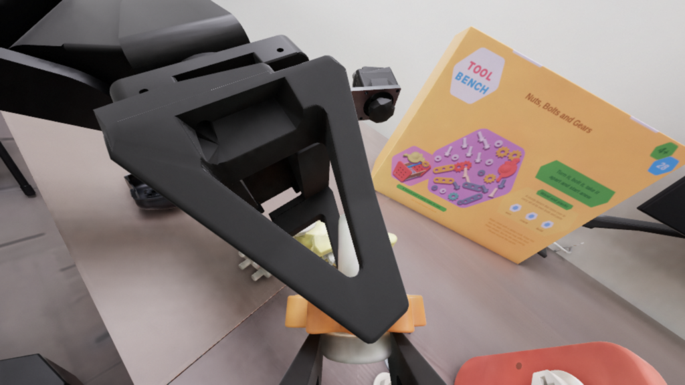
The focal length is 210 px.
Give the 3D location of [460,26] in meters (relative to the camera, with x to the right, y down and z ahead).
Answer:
(0.344, -0.485, 0.604)

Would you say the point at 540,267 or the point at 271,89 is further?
the point at 540,267

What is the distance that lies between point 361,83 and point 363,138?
57.4cm

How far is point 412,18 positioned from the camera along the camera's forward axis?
66.4 cm

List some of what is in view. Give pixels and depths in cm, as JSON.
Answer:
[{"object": "yellow cardboard toy box", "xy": [556, 152], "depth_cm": 34.0}]

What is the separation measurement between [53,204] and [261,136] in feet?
0.972

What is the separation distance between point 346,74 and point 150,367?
0.233m

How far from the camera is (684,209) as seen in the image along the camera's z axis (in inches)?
14.74

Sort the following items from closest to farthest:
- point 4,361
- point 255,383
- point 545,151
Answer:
point 255,383
point 545,151
point 4,361

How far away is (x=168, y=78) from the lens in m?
0.065

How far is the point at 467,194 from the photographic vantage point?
1.364 ft

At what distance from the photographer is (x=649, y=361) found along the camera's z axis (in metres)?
0.398

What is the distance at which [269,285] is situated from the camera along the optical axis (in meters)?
0.226

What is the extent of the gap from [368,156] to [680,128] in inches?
26.61

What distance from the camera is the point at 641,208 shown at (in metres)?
0.400

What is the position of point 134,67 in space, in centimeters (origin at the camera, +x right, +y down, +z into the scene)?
(-9.7, -5.8, 9.7)

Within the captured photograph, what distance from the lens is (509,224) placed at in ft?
1.401

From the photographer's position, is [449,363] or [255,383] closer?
[255,383]
